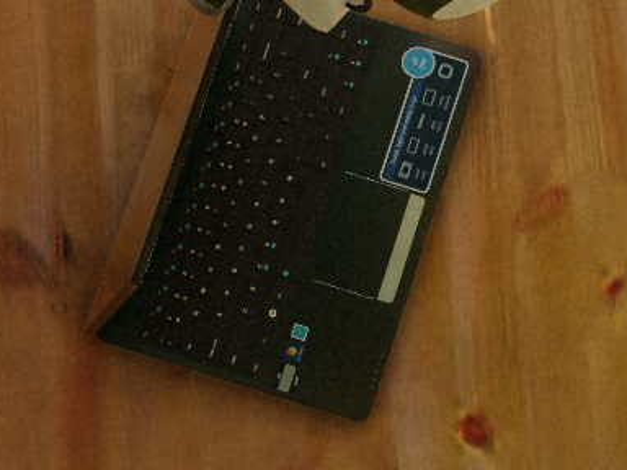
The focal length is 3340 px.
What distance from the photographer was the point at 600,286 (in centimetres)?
239.7

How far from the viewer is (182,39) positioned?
2.473 metres

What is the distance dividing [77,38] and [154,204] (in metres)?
0.289

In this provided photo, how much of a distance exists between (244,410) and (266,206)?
0.148 meters

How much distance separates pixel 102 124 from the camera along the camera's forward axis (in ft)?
8.056

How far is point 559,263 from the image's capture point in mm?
2404

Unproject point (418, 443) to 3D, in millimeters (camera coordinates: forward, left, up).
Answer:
(2368, -75, -148)

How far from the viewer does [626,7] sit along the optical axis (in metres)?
2.463

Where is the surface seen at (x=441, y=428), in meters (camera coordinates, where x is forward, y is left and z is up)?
(2.371, -0.091, -0.138)

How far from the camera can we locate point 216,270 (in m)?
2.390

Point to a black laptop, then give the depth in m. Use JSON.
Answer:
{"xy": [250, 159], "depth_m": 2.414}

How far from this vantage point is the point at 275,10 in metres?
2.448

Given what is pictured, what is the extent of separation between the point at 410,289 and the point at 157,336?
0.186 meters

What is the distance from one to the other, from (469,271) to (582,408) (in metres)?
0.130

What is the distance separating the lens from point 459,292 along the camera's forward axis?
2401 mm
